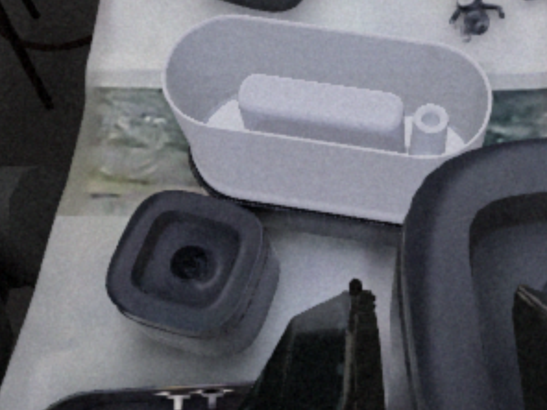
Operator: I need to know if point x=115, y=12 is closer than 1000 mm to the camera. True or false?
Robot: true
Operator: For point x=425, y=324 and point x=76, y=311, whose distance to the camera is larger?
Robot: point x=76, y=311
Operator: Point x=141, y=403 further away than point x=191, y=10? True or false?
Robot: false
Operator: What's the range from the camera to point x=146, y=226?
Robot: 364 mm
